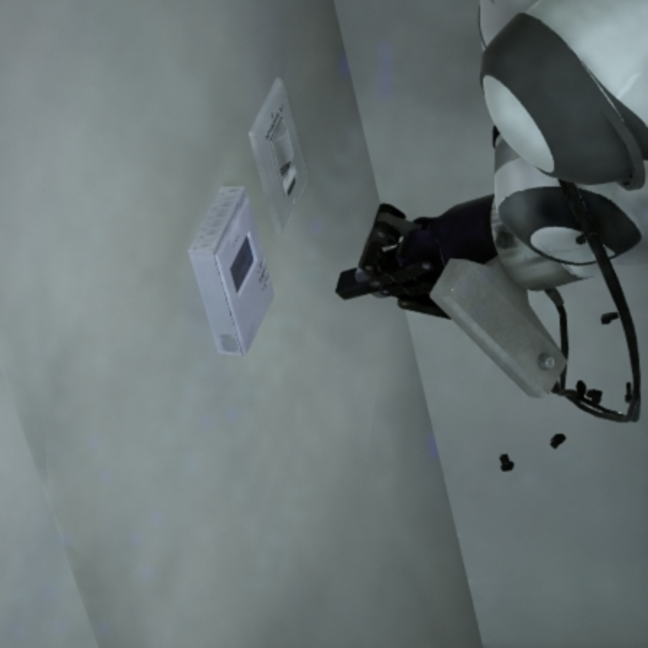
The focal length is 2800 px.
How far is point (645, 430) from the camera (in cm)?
276.1
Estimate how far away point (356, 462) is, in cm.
266.3
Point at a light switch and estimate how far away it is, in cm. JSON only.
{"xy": [278, 128], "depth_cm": 240.7}
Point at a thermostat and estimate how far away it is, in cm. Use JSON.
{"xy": [237, 291], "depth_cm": 230.8}
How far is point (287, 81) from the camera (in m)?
2.437
